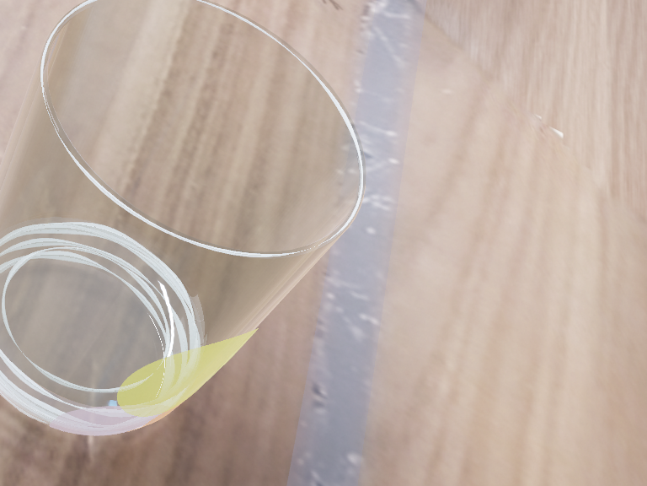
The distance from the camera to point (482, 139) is 0.528 metres.
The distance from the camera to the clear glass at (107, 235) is 0.305 metres.
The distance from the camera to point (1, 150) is 0.417 metres.
